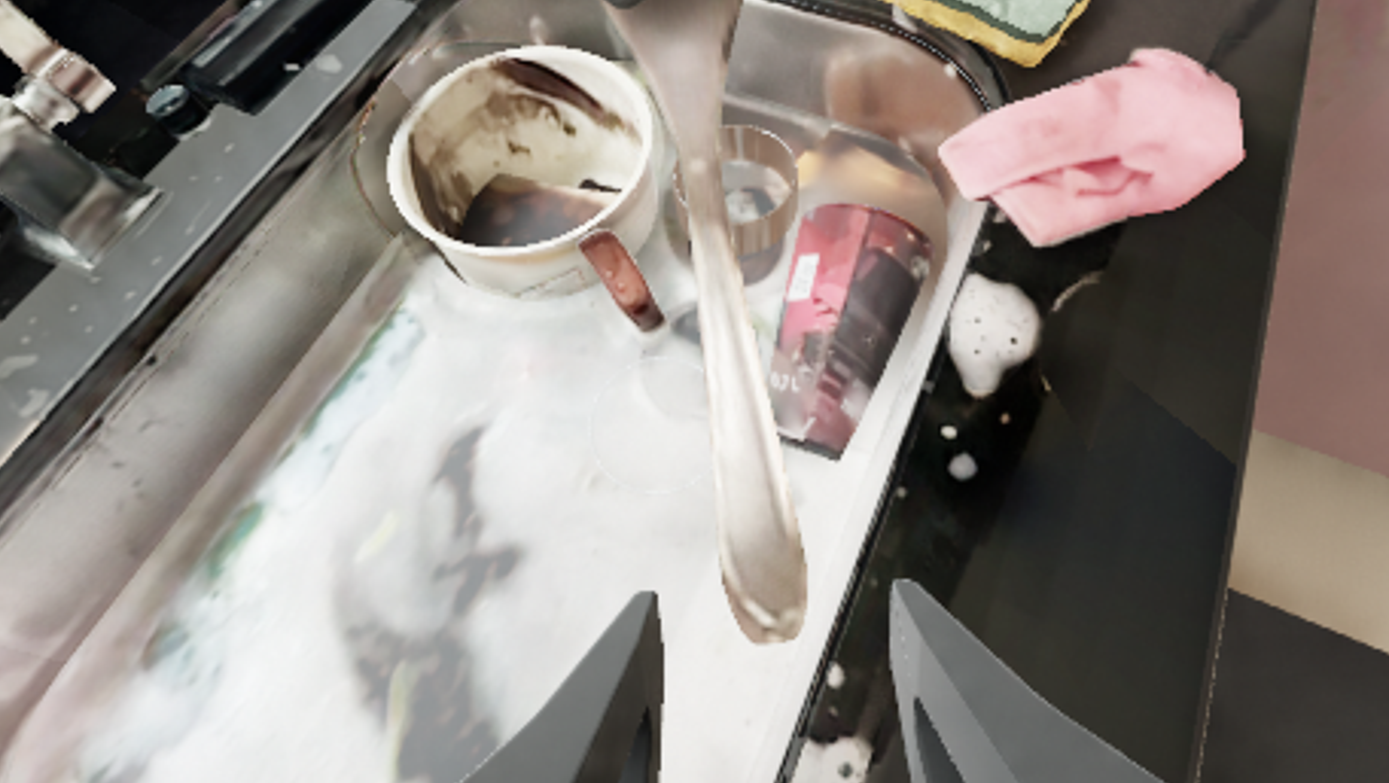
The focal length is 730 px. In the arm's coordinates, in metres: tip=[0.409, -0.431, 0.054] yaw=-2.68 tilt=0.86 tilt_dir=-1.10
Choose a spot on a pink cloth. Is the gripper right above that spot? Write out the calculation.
Pink cloth: pixel (1189, 120)
Going straight down, the gripper lands at: (775, 636)
Gap right in the image ≈ 0.212 m
Gap up in the image ≈ 0.231 m
Image right, in the arm's axes = (cos(yaw), sin(yaw)) = (cos(-2.68), sin(-2.68)) = (-0.895, -0.445)
Image up, in the arm's axes = (-sin(yaw), cos(yaw)) = (0.445, -0.895)
Move = gap right · image right + gap up · image up = 0.212 · (-0.895, -0.445) + 0.231 · (0.445, -0.895) = (-0.087, -0.301) m
New position = tip + move = (0.409, -0.431) + (-0.087, -0.301) = (0.322, -0.732) m
Distance to move = √((-0.087)² + (-0.301)²) = 0.313 m
Lined up (within 0.02 m)? 0.313 ≥ 0.02, so no
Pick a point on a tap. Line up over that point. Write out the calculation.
Tap: pixel (50, 172)
Going straight down, the gripper lands at: (775, 636)
Gap right in the image ≈ -0.317 m
Gap up in the image ≈ 0.211 m
Image right, in the arm's axes = (cos(yaw), sin(yaw)) = (cos(-2.68), sin(-2.68)) = (-0.895, -0.445)
Image up, in the arm's axes = (-sin(yaw), cos(yaw)) = (0.445, -0.895)
Move = gap right · image right + gap up · image up = -0.317 · (-0.895, -0.445) + 0.211 · (0.445, -0.895) = (0.378, -0.048) m
New position = tip + move = (0.409, -0.431) + (0.378, -0.048) = (0.787, -0.479) m
Distance to move = √(0.378² + (-0.048)²) = 0.381 m
Lined up before the move (within 0.02 m)? 0.381 ≥ 0.02, so no
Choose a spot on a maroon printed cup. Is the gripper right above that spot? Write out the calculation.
Maroon printed cup: pixel (839, 275)
Going straight down, the gripper lands at: (775, 636)
Gap right in the image ≈ 0.048 m
Gap up in the image ≈ 0.203 m
Image right, in the arm's axes = (cos(yaw), sin(yaw)) = (cos(-2.68), sin(-2.68)) = (-0.895, -0.445)
Image up, in the arm's axes = (-sin(yaw), cos(yaw)) = (0.445, -0.895)
Move = gap right · image right + gap up · image up = 0.048 · (-0.895, -0.445) + 0.203 · (0.445, -0.895) = (0.047, -0.203) m
New position = tip + move = (0.409, -0.431) + (0.047, -0.203) = (0.456, -0.634) m
Distance to move = √(0.047² + (-0.203)²) = 0.208 m
Lined up (within 0.02 m)? 0.208 ≥ 0.02, so no
